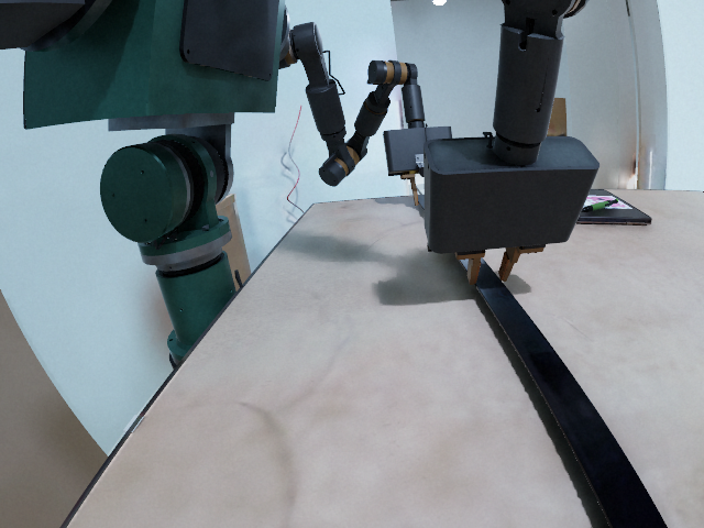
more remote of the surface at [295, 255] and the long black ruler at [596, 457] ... surface at [295, 255]
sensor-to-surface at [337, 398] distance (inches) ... 10
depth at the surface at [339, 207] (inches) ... 33
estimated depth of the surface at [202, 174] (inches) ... 15
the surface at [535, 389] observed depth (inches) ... 9
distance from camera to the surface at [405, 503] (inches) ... 7
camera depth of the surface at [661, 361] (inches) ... 9
